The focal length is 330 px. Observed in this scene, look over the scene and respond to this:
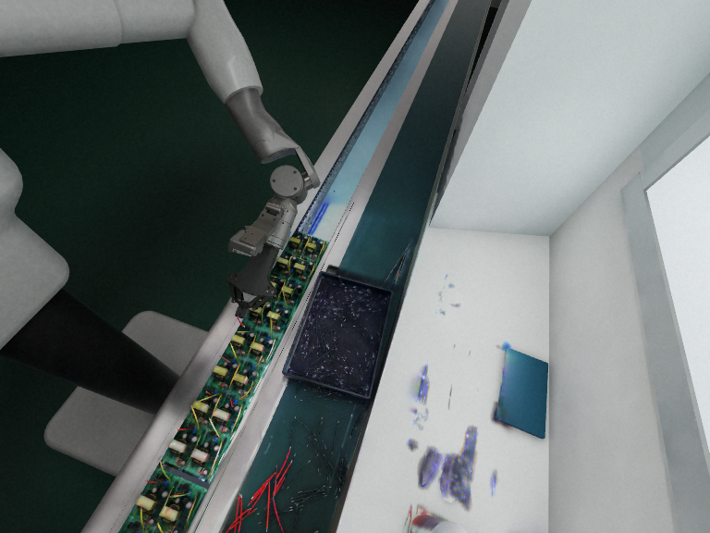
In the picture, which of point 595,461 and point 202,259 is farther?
point 202,259

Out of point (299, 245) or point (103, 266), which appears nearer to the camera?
point (299, 245)

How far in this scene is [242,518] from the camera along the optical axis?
0.500 metres

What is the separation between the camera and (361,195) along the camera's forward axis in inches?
36.00

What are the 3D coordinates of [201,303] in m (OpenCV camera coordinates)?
(-0.716, 0.175, 1.530)

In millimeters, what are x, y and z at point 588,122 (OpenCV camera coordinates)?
(486, -299, 680)

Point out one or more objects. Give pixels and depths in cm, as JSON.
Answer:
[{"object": "dark tray", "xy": [351, 282], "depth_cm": 72.2}, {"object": "conveyor rail", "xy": [216, 498], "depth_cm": 52.1}, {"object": "teal box", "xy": [530, 396], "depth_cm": 71.8}, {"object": "green circuit board panel", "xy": [259, 333], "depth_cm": 68.0}]

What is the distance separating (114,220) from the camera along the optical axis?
5.676 ft

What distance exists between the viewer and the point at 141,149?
203.5 centimetres

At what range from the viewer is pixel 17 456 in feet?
3.787

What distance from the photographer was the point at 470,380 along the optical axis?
736mm

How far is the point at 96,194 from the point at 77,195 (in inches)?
3.74

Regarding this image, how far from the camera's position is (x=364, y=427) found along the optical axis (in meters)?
0.570

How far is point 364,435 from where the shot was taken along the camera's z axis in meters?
0.551

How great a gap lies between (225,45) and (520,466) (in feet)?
3.084

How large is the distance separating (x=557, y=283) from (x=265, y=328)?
2.452 feet

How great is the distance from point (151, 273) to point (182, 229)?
29.1 cm

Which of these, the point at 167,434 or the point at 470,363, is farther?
the point at 470,363
